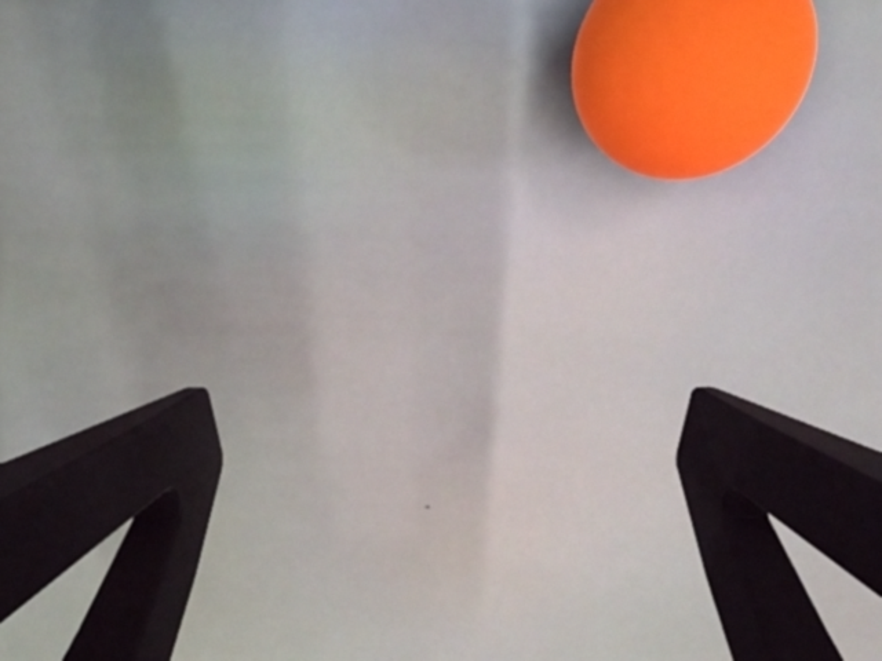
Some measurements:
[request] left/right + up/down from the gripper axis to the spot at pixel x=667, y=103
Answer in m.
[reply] right: 0.035 m, up: 0.040 m
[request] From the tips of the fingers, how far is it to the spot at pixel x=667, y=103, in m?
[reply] approx. 0.061 m
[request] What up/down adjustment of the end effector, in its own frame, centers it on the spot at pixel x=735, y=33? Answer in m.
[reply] up: 0.050 m
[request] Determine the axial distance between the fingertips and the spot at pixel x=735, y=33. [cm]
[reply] approx. 2.9 cm
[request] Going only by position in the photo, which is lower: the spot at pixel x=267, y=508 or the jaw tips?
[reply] the spot at pixel x=267, y=508
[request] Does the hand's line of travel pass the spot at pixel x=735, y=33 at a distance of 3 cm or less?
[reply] no
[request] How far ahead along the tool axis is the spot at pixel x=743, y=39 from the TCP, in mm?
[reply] approx. 29 mm
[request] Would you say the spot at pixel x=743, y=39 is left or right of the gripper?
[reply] right
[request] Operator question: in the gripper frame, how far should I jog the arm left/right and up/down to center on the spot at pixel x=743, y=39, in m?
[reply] right: 0.044 m, up: 0.049 m
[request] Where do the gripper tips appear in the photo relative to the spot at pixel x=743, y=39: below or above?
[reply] below
